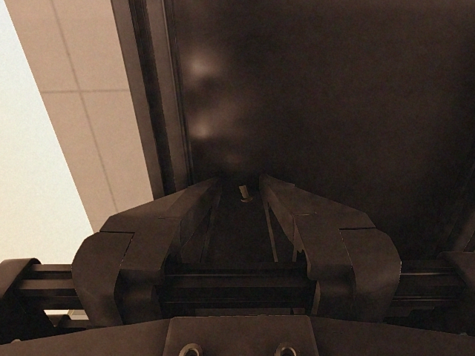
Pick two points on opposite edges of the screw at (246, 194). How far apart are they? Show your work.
Real size ≈ 1.1 cm
Opposite edges: (245, 183), (248, 201)
Size in the image = sqrt((248 - 245)^2 + (201 - 183)^2) = 18 px
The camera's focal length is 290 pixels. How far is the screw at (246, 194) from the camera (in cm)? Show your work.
Distance from the camera = focal length * real size / size in the image = 290 * 1.1 / 18 = 17.7 cm
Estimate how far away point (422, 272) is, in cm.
9.1
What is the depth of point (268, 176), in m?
0.159
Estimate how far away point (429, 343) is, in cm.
6.2
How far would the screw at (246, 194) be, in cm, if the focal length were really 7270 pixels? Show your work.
Distance from the camera = focal length * real size / size in the image = 7270 * 1.1 / 18 = 444.3 cm
